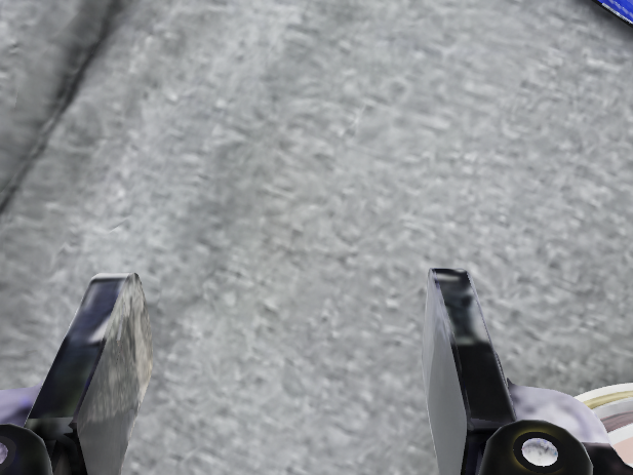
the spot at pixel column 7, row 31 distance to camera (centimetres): 21.9
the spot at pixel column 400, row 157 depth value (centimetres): 23.2
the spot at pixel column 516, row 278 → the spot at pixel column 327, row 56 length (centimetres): 8.8
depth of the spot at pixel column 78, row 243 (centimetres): 23.6
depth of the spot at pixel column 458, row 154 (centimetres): 23.1
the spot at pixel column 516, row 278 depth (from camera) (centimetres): 22.7
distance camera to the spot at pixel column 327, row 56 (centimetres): 23.4
